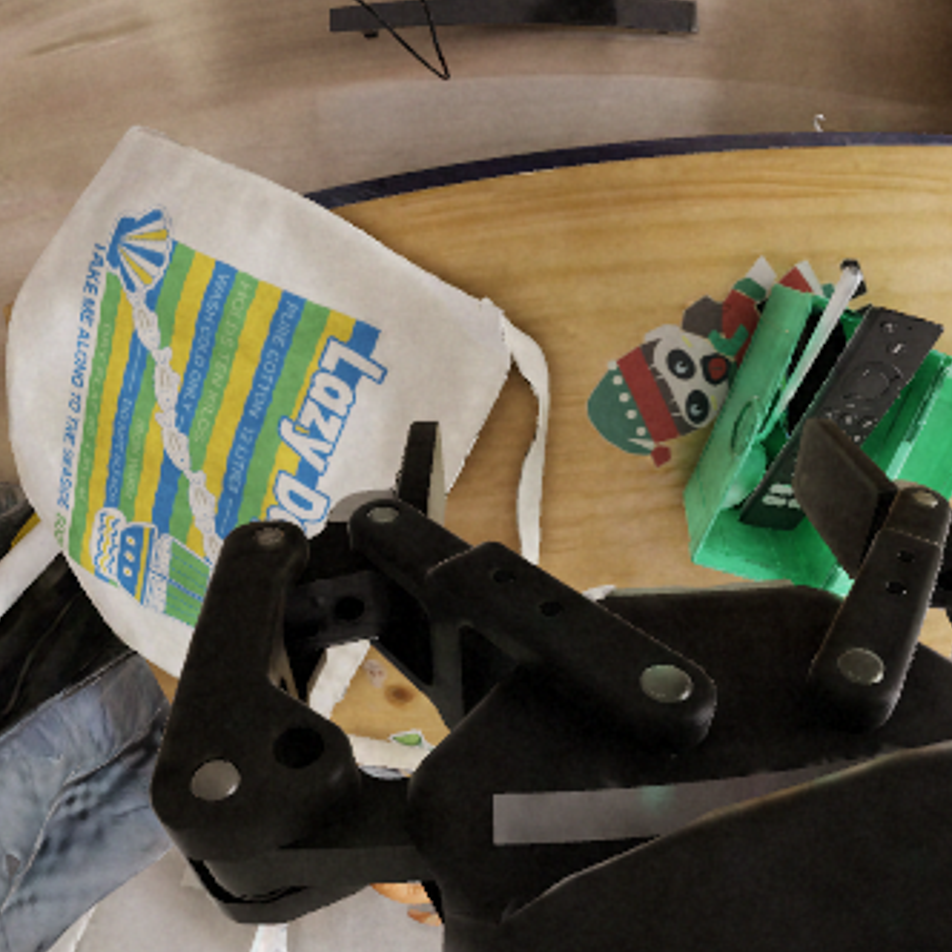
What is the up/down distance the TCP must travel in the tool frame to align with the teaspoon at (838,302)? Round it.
up 1 cm
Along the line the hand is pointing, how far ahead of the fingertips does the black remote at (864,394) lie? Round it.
10 cm
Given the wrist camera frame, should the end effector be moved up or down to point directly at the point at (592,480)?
down
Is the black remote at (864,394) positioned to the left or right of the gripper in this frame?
right
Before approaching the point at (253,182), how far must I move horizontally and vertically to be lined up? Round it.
left 15 cm, up 5 cm
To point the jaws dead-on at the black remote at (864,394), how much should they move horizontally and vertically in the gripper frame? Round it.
right 13 cm, down 3 cm
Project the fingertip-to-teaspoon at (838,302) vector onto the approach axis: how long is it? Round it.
10 cm
